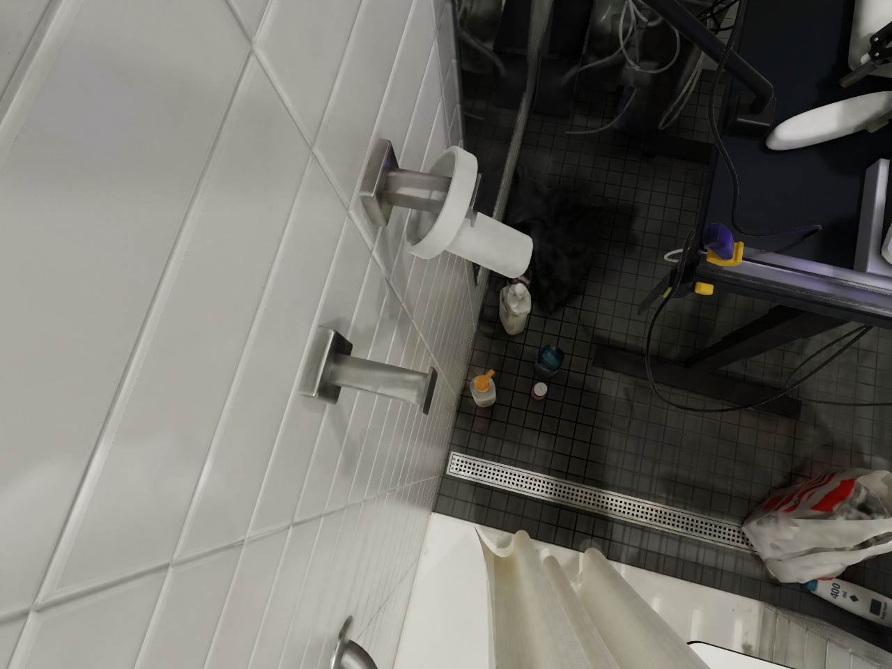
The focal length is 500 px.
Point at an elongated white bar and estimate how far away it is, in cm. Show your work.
Position in the image: (824, 129)
Opposite edges: (825, 105), (834, 138)
Size in the image = √((834 − 825)² + (138 − 105)²) = 34 px
Physical size ≈ 4.8 cm
Distance from the camera = focal length × physical size ÷ size in the image = 500 × 4.8 ÷ 34 = 70.6 cm
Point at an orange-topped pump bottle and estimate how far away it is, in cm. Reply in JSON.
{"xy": [487, 396], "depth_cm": 134.5}
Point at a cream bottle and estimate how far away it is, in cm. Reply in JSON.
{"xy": [514, 323], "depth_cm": 146.0}
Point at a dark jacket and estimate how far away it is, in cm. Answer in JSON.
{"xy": [558, 221], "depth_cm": 158.7}
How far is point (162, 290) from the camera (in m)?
0.196
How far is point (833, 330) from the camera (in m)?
1.513
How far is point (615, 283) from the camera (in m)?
1.613
